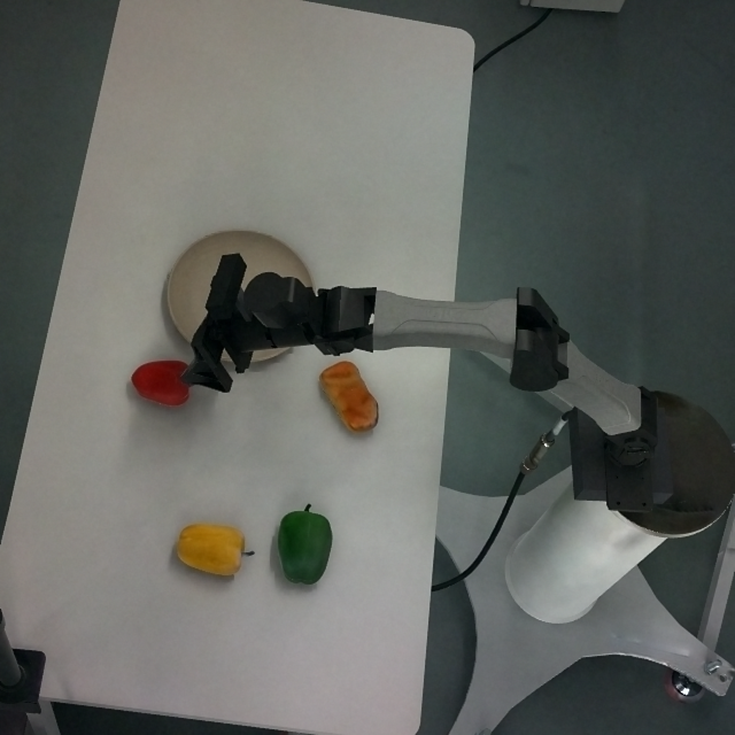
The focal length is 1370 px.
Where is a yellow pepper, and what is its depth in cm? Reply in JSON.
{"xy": [221, 543], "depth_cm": 183.3}
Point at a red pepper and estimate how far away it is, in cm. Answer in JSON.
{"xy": [152, 383], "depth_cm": 193.1}
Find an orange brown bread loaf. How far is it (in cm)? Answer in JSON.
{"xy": [346, 374], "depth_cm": 199.2}
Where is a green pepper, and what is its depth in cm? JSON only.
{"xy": [301, 533], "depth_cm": 185.5}
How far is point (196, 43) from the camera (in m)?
2.240
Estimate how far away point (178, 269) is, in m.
2.041
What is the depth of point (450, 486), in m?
2.874
